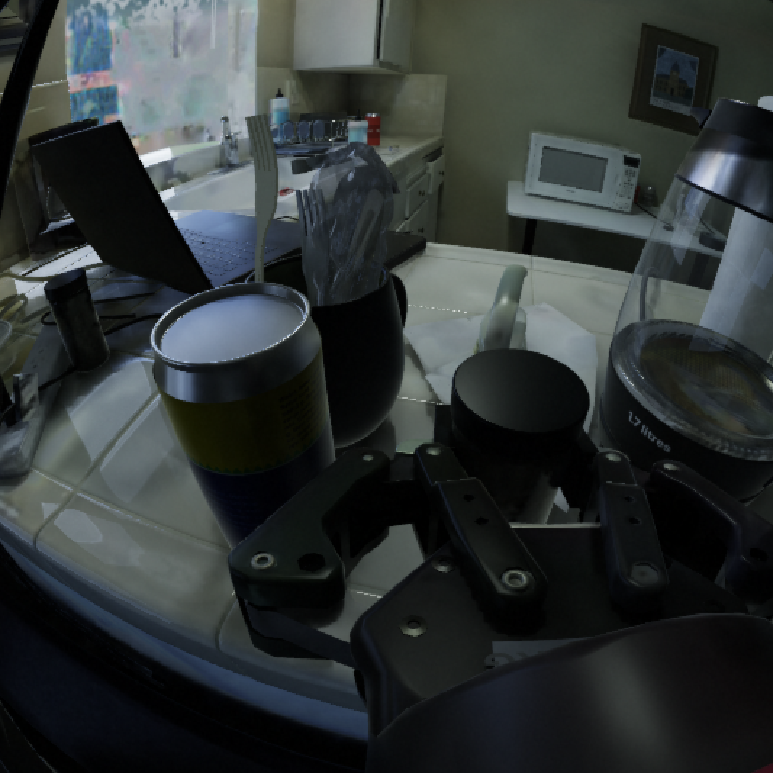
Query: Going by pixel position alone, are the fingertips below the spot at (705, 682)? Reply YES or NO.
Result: NO.
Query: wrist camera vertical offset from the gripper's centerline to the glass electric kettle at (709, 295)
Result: 5.4 cm up.
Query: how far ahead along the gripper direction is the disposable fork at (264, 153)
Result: ~5.1 cm.
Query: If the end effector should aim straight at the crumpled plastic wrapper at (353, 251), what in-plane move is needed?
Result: 7.4 cm to the left and 6.7 cm up.
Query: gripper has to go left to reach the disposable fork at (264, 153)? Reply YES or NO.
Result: YES.
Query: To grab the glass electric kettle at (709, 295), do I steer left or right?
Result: Right.
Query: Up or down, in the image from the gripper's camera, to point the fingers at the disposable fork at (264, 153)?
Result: Up.
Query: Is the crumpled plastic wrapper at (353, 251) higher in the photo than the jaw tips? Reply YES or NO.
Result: YES.
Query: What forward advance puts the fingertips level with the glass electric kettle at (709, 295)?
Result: ~3.1 cm.
